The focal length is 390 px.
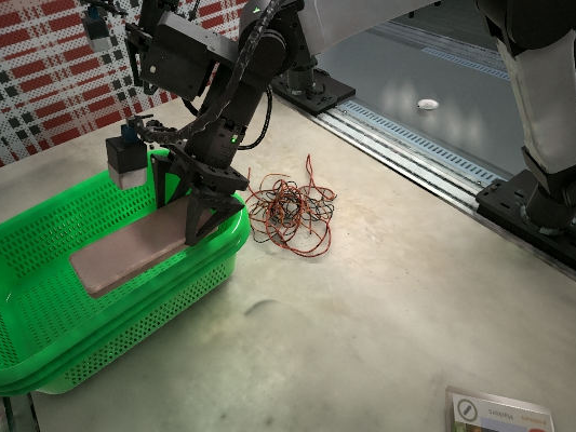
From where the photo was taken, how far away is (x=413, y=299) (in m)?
0.572

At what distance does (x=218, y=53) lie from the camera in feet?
1.254

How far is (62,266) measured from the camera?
0.615 meters

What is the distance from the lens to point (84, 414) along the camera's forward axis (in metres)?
0.481

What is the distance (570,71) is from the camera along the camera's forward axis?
42.6 cm

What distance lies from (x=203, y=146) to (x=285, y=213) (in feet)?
1.008

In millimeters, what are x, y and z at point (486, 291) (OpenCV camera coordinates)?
(285, 108, 575)

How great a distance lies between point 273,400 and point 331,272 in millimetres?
209

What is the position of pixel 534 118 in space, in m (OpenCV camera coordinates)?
(0.286, -0.114, 0.468)

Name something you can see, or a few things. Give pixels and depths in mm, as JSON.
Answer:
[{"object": "pink case", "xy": [101, 271], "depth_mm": 421}, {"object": "green basket", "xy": [165, 287], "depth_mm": 473}]

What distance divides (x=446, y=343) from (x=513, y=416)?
0.105m

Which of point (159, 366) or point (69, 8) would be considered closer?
point (159, 366)

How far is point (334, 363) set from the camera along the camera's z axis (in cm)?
51.1

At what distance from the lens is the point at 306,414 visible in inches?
18.47

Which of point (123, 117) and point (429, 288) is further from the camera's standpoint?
point (123, 117)

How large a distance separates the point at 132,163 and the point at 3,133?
2.474 feet

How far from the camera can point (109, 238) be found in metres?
0.456

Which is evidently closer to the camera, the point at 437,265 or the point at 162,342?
the point at 162,342
